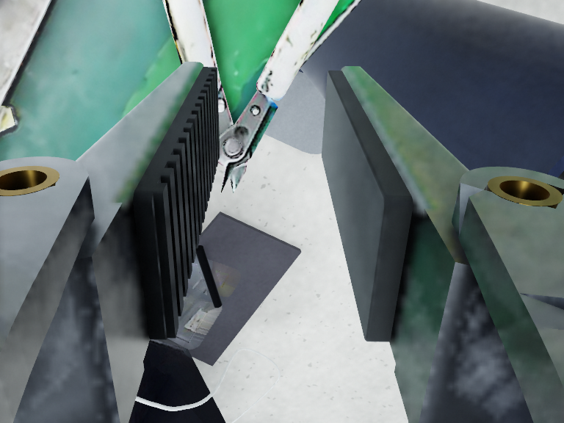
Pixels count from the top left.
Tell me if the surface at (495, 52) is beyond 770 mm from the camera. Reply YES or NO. NO.
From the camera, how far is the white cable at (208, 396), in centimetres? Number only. 68.6
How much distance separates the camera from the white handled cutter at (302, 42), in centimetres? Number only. 19.5
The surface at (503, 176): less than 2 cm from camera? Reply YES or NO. NO.
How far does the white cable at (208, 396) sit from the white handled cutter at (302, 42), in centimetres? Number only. 59.4
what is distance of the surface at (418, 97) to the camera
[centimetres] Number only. 36.8
